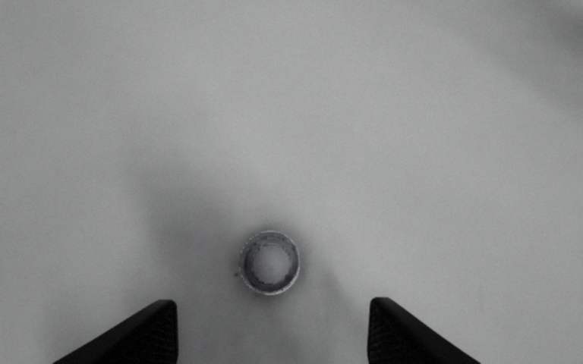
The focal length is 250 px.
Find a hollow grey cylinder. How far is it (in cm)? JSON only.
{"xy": [278, 260], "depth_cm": 13.6}
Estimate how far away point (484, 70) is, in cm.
20.8
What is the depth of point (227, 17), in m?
0.240
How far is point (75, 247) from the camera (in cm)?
14.1
